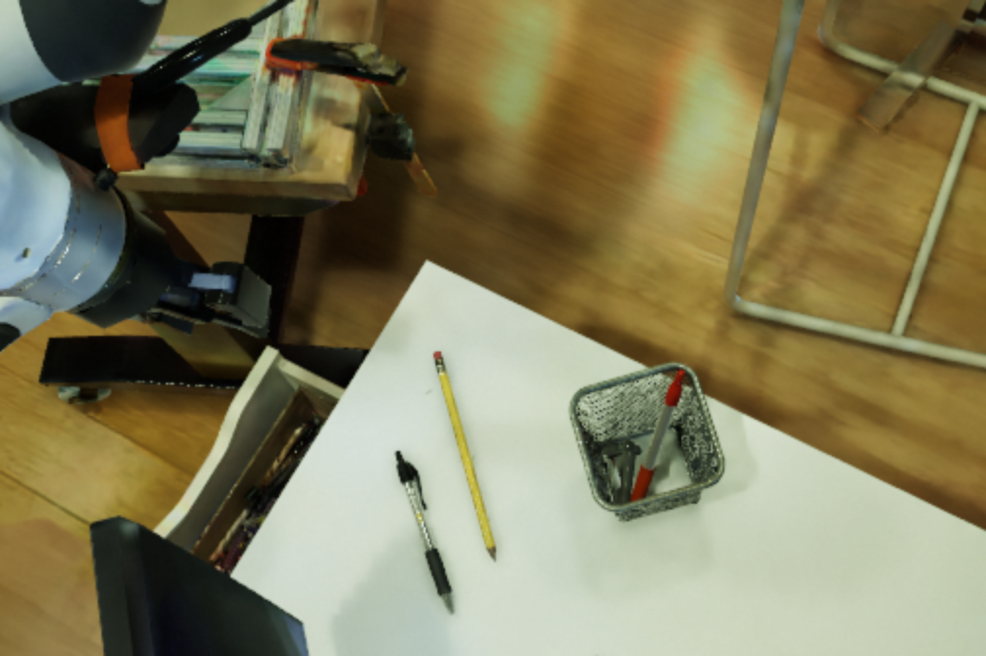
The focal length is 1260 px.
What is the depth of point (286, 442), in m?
1.43
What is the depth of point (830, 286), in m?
1.84
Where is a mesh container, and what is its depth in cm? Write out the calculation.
Location: (666, 483)
Endpoints: (582, 460), (712, 423)
Apparent size = sqrt((712 - 582)^2 + (460 - 423)^2) = 135 px
Physical size ≈ 9.8 cm
Depth = focal length * physical size / apparent size = 1260 * 9.8 / 135 = 91.5 cm
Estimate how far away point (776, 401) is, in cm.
178.9
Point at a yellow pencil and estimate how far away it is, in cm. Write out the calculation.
Location: (479, 498)
Endpoints: (435, 351), (495, 561)
Apparent size = sqrt((495 - 435)^2 + (561 - 351)^2) = 218 px
Physical size ≈ 18.8 cm
Depth = focal length * physical size / apparent size = 1260 * 18.8 / 218 = 108.7 cm
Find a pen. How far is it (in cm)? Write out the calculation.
Location: (438, 571)
Endpoints: (396, 447), (452, 600)
Apparent size = sqrt((452 - 396)^2 + (600 - 447)^2) = 163 px
Physical size ≈ 13.6 cm
Depth = focal length * physical size / apparent size = 1260 * 13.6 / 163 = 105.1 cm
